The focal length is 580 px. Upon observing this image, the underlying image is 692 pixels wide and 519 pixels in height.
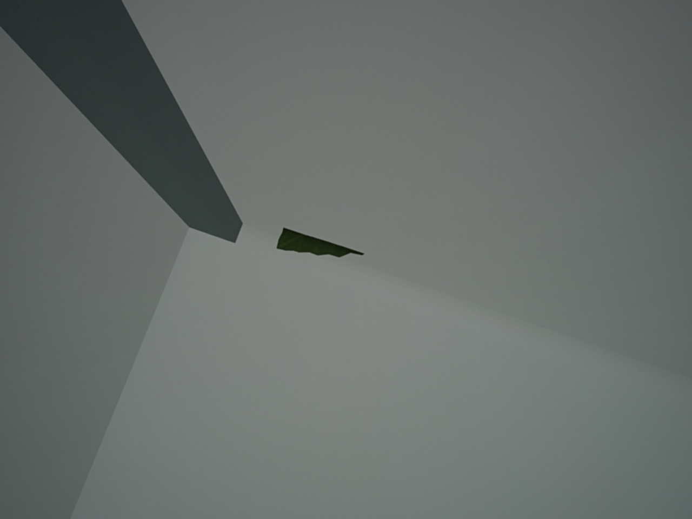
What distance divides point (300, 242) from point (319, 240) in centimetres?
1.6

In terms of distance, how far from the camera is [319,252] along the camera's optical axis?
489 millimetres

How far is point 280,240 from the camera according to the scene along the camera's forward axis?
1.622 ft

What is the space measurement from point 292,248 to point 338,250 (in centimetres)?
3.8

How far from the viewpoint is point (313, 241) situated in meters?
0.49

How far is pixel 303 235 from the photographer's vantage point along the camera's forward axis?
0.50 metres

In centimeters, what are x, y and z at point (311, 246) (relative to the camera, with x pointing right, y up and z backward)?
(-2.9, 1.1, -49.1)

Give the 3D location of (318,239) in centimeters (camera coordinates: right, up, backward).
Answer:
(-2.3, 1.7, -49.3)

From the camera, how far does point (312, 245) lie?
19.34 inches

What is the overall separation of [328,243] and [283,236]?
4.0 cm

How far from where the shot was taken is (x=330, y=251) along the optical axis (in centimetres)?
49.0

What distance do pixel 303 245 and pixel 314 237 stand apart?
0.01m

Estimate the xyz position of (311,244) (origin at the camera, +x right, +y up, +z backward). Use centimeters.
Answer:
(-2.9, 1.3, -49.2)

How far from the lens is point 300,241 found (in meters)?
0.49

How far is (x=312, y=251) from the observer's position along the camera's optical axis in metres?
0.49

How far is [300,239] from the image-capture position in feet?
1.62

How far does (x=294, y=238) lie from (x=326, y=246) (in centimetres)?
2.9
